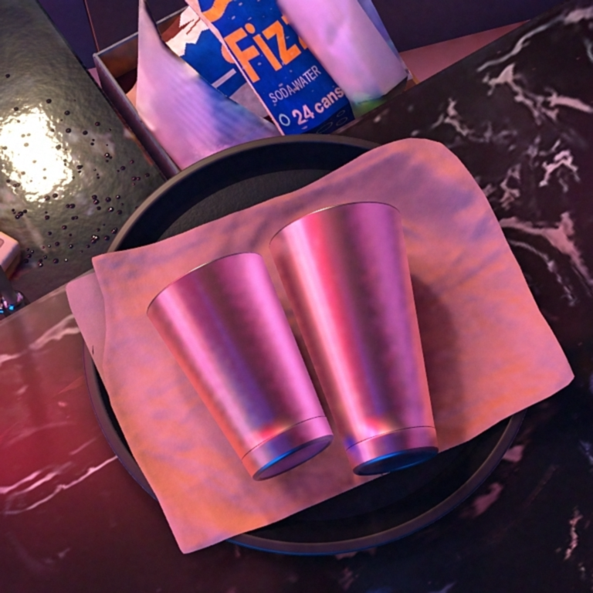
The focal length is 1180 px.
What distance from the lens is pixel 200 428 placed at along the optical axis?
2.687ft

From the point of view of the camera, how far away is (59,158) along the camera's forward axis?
3.340ft

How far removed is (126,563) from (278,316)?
7.62 inches

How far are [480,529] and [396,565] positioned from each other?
0.06 m

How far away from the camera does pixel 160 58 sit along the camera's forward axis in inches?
39.59

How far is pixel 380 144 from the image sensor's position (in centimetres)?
90.1

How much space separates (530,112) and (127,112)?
36.5cm

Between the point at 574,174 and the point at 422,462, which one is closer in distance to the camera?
the point at 422,462

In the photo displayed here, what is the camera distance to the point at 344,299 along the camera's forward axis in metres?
0.77

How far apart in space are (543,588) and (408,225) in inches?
10.92

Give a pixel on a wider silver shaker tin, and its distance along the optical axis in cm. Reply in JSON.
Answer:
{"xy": [372, 323], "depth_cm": 76.5}

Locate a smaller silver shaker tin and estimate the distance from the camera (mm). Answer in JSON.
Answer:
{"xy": [215, 302], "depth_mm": 766}

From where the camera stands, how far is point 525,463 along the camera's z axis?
81.3 centimetres

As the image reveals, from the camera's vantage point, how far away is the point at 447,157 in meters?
0.87

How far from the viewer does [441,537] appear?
79.3 cm

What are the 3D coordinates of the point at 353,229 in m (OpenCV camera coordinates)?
(0.037, -0.044, 0.779)

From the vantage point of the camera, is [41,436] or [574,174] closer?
[41,436]

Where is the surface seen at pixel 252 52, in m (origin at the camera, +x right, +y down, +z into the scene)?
(-0.037, -0.204, 0.990)

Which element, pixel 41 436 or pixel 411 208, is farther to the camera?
pixel 411 208
